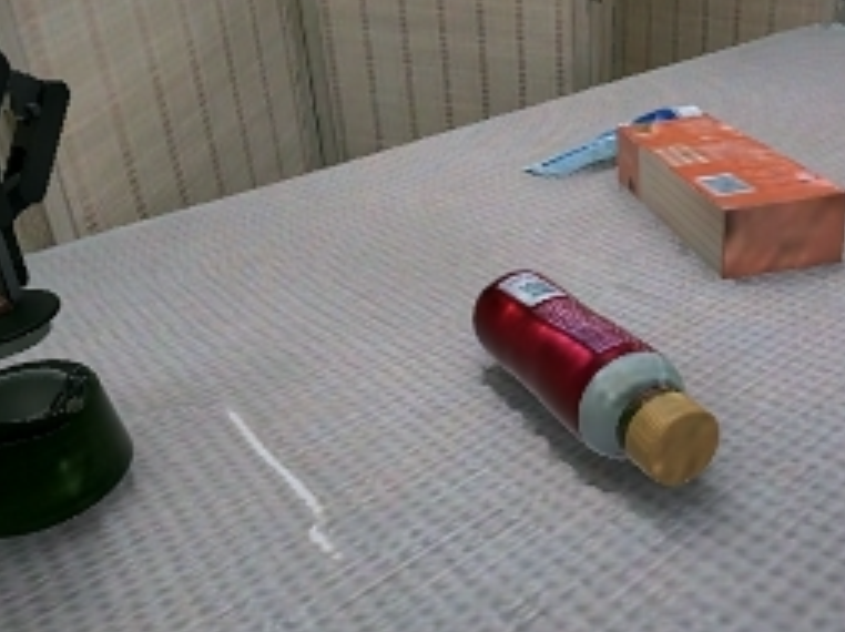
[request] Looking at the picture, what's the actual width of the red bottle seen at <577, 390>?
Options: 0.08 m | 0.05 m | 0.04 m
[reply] 0.05 m
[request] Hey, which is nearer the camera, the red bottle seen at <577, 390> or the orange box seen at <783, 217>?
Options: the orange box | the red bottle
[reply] the red bottle
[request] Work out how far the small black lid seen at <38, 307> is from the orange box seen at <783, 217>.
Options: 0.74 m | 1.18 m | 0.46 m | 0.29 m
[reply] 0.46 m
